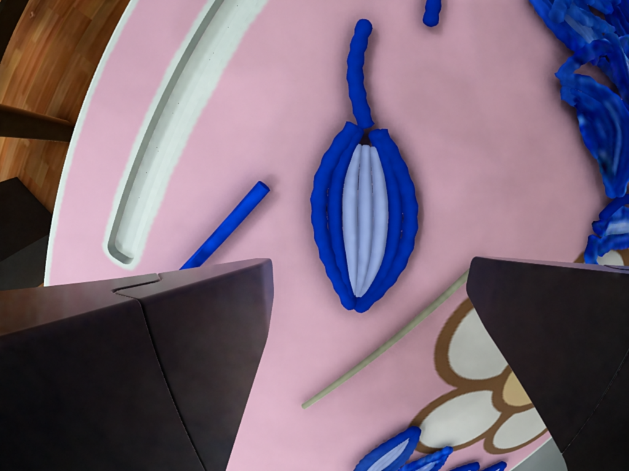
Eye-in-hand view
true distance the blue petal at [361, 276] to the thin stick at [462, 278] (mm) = 45
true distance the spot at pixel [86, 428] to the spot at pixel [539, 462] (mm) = 339
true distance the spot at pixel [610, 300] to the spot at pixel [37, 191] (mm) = 627
